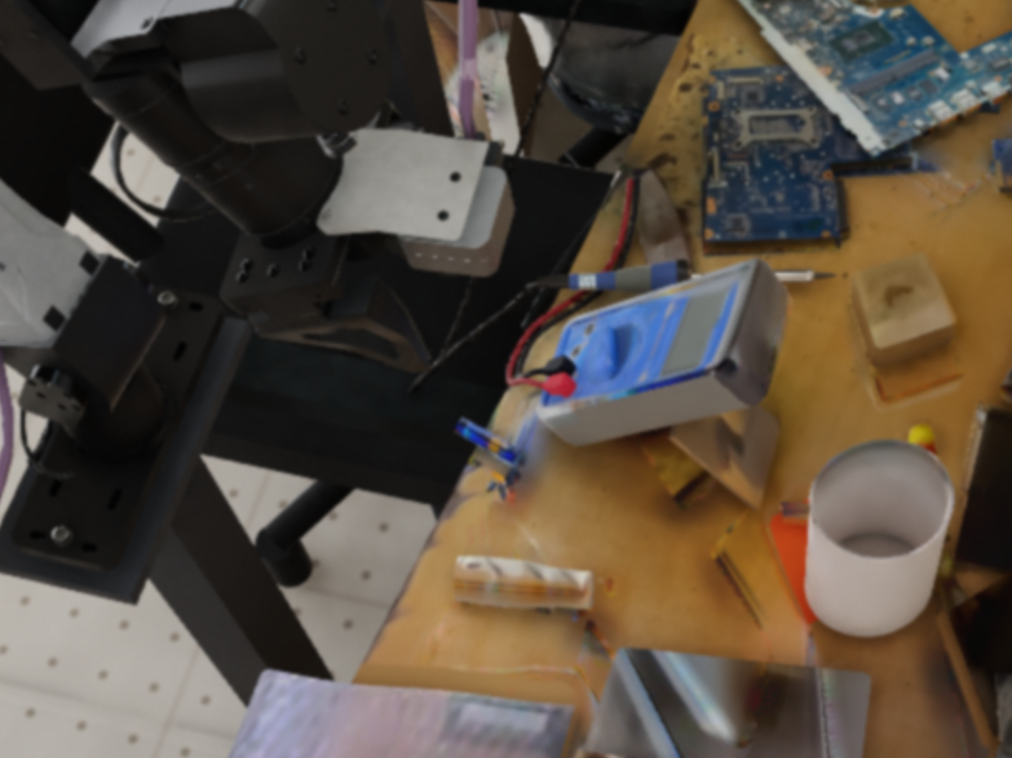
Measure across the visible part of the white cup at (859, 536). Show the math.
Physical span ≈ 7.6 cm
Edge pixels: (808, 533), (942, 541)
Span in the image = √((942 − 808)² + (541 − 533)²) = 134 px
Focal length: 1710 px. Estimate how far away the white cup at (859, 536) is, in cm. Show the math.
Distance = focal length × physical span ÷ span in the image = 1710 × 7.6 ÷ 134 = 97.0 cm
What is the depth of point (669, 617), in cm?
105.6
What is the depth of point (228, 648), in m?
1.372
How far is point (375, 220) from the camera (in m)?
0.724
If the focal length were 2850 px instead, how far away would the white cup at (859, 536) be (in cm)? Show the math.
Distance = focal length × physical span ÷ span in the image = 2850 × 7.6 ÷ 134 = 161.6 cm
